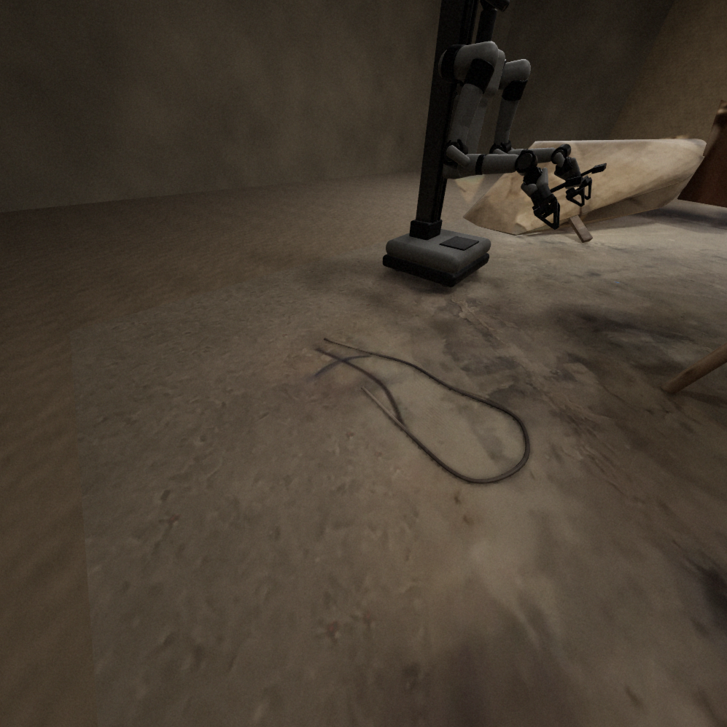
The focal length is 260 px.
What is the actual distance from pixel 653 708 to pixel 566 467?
0.399 meters

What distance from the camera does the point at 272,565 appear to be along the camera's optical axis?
1.721 ft

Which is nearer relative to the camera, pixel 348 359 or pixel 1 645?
pixel 1 645

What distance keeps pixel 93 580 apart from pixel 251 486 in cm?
31.4

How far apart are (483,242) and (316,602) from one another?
1.720 metres

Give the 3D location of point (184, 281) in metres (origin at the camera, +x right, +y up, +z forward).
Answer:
(-1.073, 0.488, 1.550)

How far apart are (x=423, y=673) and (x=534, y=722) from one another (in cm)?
16.8

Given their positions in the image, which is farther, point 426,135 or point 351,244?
point 351,244

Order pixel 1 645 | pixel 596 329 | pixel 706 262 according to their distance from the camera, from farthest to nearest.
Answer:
pixel 706 262 > pixel 596 329 > pixel 1 645

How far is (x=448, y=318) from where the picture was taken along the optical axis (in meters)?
1.238

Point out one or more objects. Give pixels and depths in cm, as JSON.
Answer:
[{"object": "thin grey cable", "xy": [500, 477], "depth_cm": 64.7}]

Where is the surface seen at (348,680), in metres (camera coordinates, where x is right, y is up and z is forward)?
(-0.024, -0.518, 0.410)

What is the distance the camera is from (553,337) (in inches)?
43.91

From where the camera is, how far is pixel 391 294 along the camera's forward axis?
1.421 meters

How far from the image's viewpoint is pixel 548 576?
506 millimetres

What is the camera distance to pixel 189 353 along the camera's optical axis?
1.044 meters

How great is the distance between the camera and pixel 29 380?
933 mm

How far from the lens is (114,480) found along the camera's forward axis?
2.161ft
